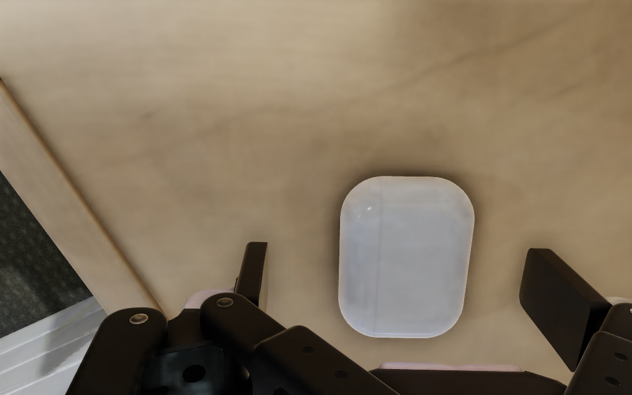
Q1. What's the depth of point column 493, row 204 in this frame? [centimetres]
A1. 17.0 cm

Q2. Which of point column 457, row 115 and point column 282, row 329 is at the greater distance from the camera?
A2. point column 457, row 115

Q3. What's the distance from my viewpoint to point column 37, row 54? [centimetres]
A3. 15.4 cm

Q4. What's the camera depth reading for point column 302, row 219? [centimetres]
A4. 17.3 cm

